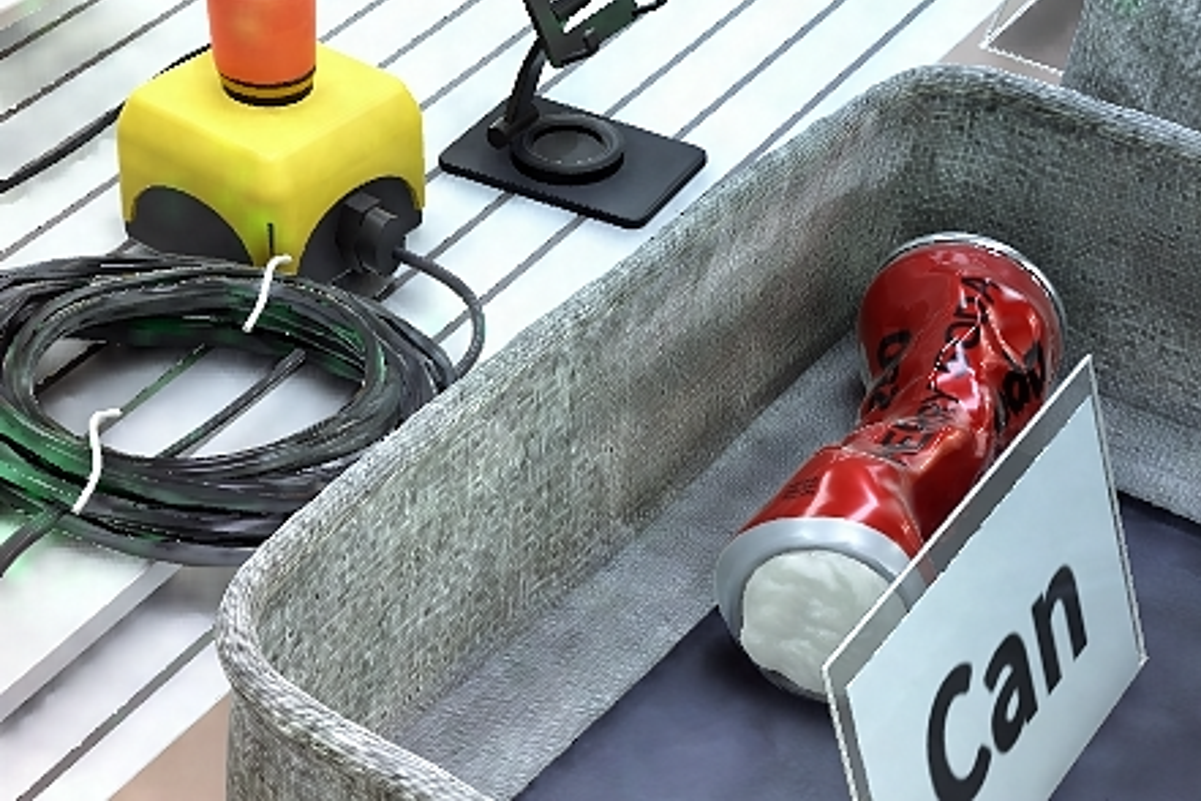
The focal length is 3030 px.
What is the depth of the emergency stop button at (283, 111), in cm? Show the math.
Real size ≈ 9.8 cm
Edges: (138, 85), (424, 137)
Size in pixels = √((424 - 138)² + (137 - 85)²) = 291 px
Depth = focal length · real size / size in pixels = 3030 · 9.8 / 291 = 102.0 cm
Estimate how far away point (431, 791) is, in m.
0.53
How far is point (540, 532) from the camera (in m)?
0.67
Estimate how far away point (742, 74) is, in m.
1.19
